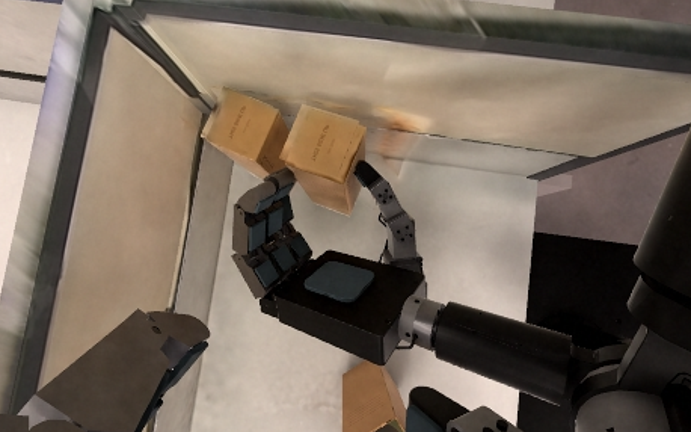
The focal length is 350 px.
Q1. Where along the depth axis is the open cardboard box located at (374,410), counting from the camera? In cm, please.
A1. 39.5 centimeters

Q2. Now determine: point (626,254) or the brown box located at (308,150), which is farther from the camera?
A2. Point (626,254)

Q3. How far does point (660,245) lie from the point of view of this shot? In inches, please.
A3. 7.3 inches

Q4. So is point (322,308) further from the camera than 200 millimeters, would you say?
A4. Yes

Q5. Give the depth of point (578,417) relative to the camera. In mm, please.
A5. 228 millimeters

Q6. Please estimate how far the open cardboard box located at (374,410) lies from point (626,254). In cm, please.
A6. 85.1 centimeters

